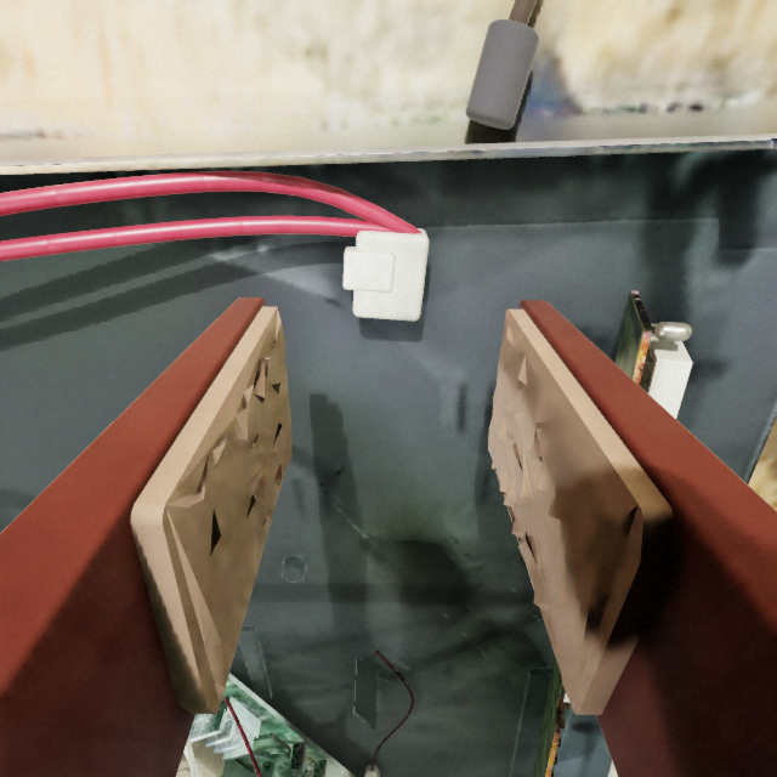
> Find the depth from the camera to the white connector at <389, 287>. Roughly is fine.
Roughly 0.09 m
